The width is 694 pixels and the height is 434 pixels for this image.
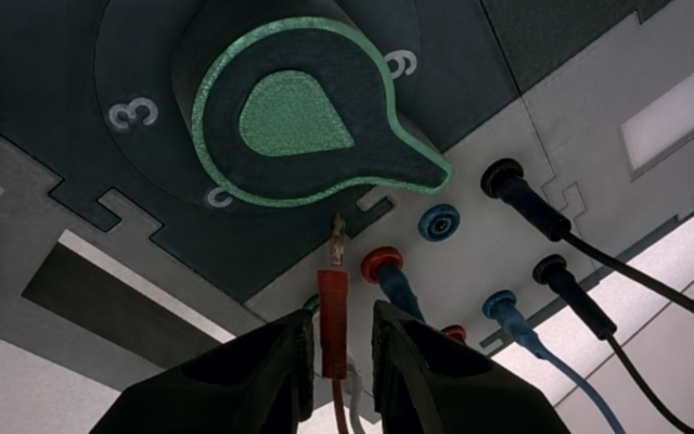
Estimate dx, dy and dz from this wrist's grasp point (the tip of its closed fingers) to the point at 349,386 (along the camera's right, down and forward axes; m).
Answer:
(0.002, 0.017, 0.008)

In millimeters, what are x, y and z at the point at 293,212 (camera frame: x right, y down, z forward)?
(-15, -1, 150)

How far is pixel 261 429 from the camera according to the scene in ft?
0.416

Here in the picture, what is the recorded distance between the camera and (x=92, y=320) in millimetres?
155

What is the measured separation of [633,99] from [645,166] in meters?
0.034

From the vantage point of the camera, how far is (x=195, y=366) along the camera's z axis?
0.103 m

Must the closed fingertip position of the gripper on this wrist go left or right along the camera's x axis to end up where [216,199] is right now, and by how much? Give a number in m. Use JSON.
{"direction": "left", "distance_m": 0.032}

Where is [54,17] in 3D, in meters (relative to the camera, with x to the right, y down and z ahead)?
(-0.054, -0.037, 0.103)

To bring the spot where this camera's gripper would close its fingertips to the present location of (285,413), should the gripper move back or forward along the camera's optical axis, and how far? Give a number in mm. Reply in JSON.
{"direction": "back", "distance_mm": 19}

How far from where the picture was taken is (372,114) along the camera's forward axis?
11.7 centimetres

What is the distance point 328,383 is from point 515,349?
24.8 cm

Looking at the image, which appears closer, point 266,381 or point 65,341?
point 266,381

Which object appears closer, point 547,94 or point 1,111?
point 1,111

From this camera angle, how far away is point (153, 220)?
13.7 cm

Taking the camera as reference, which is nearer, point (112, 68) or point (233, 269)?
point (112, 68)

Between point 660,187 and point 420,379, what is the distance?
0.500 feet

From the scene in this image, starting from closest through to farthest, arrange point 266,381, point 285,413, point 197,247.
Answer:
point 266,381 → point 285,413 → point 197,247

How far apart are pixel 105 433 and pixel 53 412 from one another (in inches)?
9.85

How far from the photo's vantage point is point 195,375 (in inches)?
4.04

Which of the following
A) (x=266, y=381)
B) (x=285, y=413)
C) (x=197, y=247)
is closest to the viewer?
(x=266, y=381)

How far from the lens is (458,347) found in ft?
0.362

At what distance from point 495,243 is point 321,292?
0.069m

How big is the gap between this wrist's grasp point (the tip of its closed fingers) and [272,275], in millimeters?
29

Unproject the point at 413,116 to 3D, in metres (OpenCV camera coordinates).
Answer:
(0.017, -0.026, 0.145)

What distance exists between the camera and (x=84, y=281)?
0.536 ft

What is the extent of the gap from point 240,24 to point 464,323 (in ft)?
0.484

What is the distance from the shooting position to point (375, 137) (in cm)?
12.1
